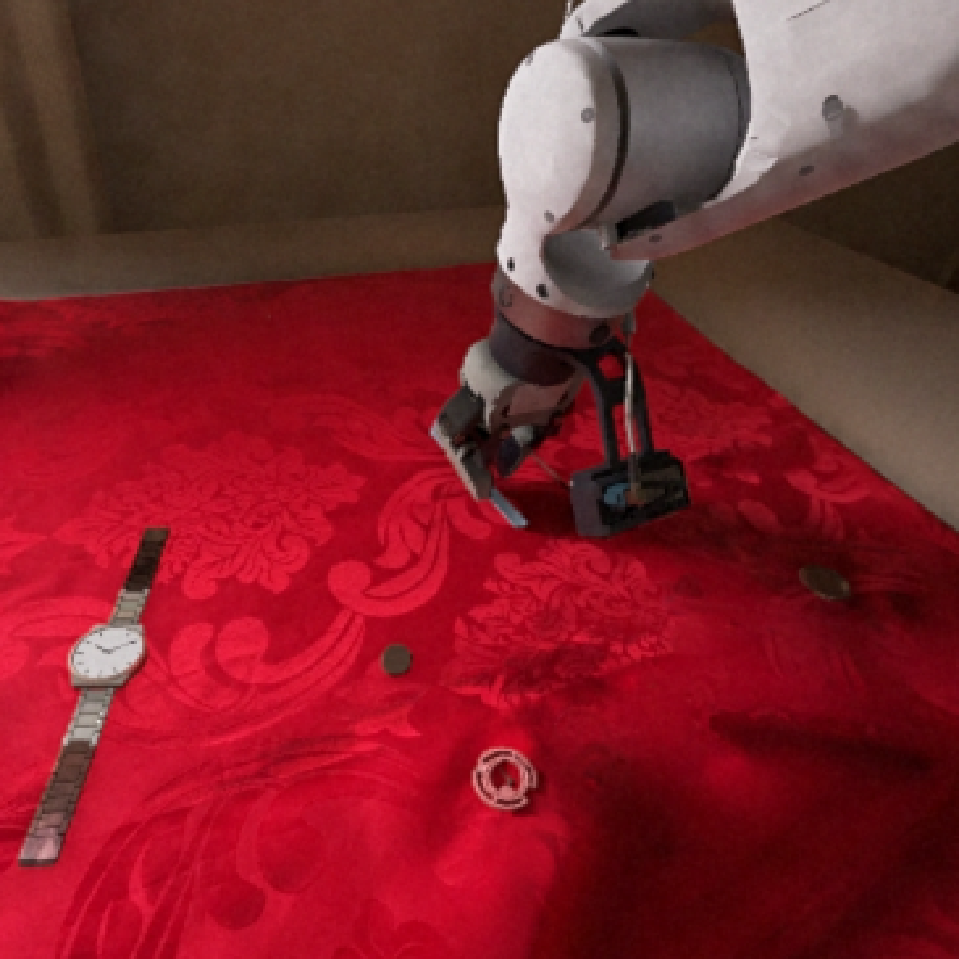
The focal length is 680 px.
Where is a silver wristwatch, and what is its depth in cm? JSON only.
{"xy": [119, 642], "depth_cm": 35.9}
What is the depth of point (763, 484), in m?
0.56
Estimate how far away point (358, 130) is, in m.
1.10
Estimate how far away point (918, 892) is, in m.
0.32
